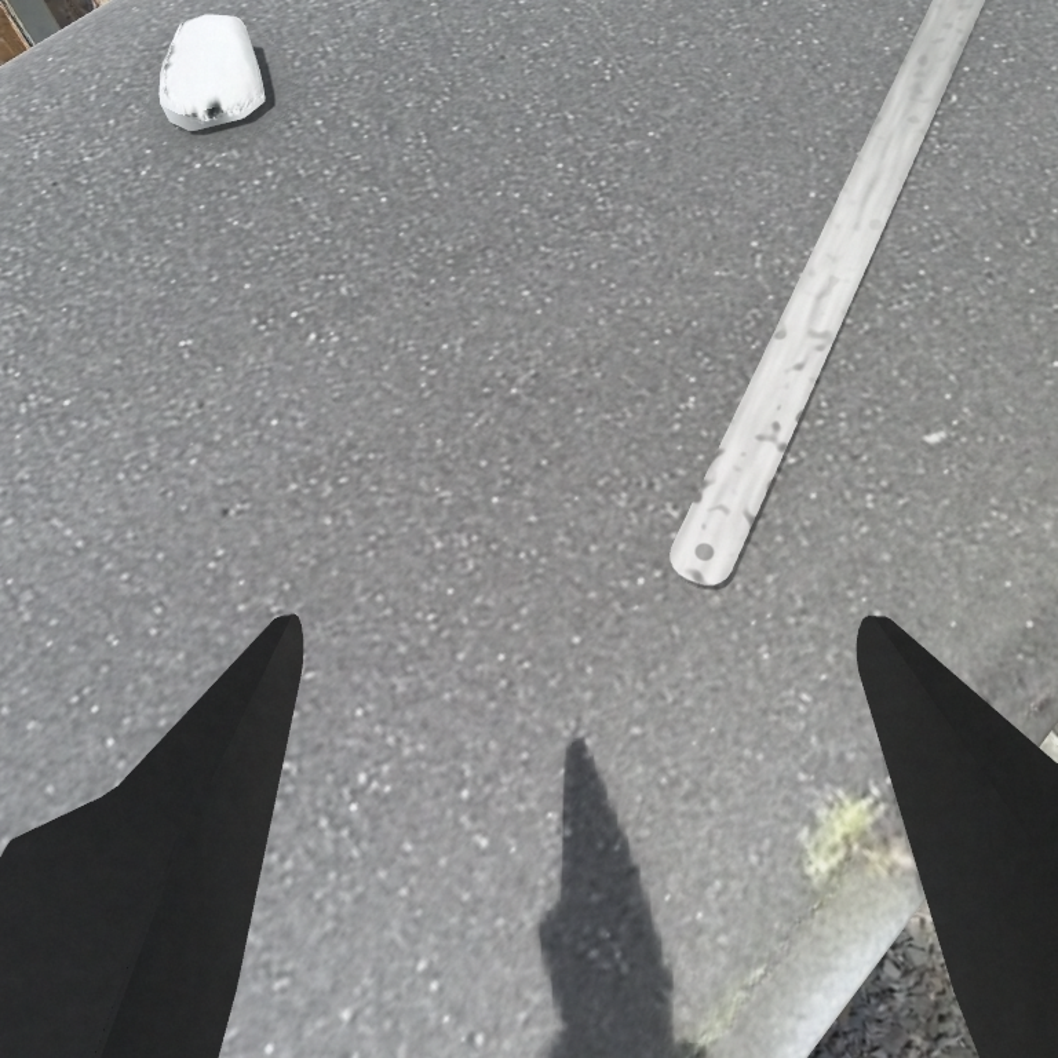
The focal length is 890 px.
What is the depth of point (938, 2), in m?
0.253
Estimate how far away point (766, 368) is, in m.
0.205
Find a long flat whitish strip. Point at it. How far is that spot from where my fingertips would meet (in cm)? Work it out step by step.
Where the fingertips would meet: pixel (578, 607), depth: about 9.8 cm
Long flat whitish strip: pixel (777, 383), depth: about 20.3 cm
Forward = object depth - fingertip depth = 20.3 - 9.8 = 10.5 cm
Right of the fingertips: about 5.2 cm
Down from the fingertips: about -4.2 cm
Straight-line distance = sqrt(forward^2 + right^2 + down^2) = sqrt(10.5^2 + 5.2^2 + (-4.2)^2) = 12.4 cm
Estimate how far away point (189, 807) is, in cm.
6.6
